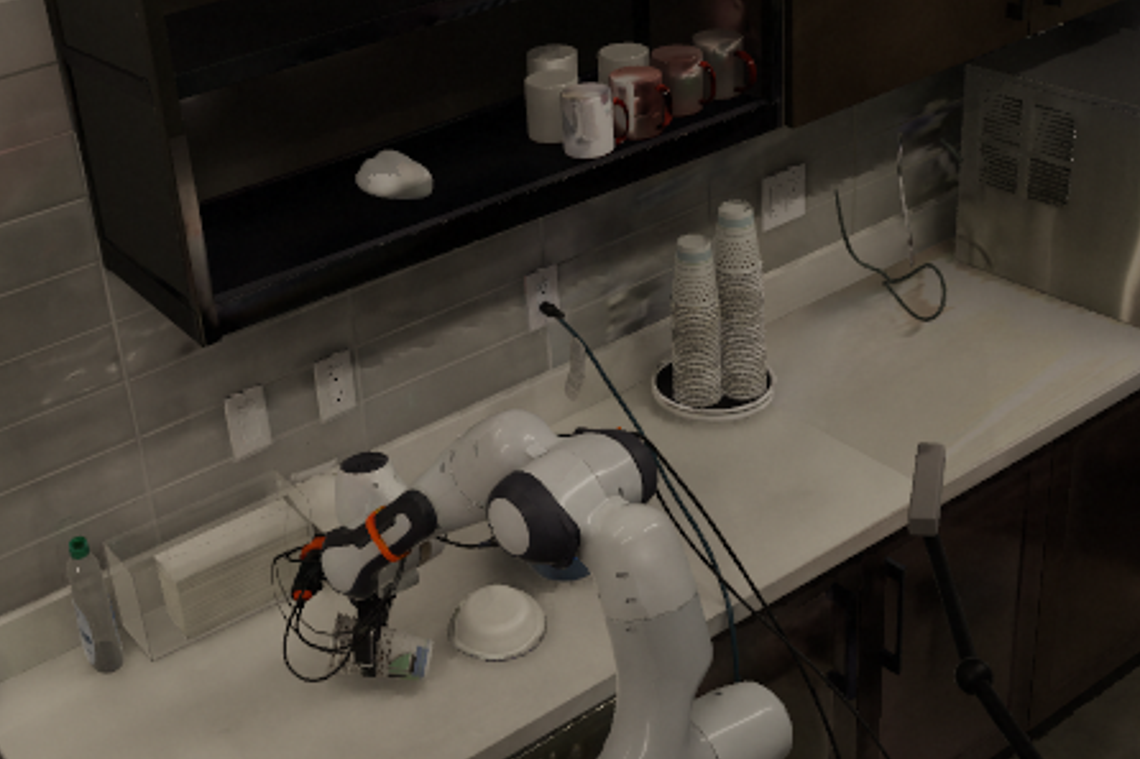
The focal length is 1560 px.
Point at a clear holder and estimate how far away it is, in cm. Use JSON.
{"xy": [226, 586], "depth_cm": 244.9}
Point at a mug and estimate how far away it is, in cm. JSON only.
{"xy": [716, 49], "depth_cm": 249.7}
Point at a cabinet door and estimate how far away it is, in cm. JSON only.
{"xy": [883, 11], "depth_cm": 256.0}
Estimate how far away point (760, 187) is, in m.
3.06
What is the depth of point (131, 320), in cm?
235.7
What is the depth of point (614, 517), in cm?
173.9
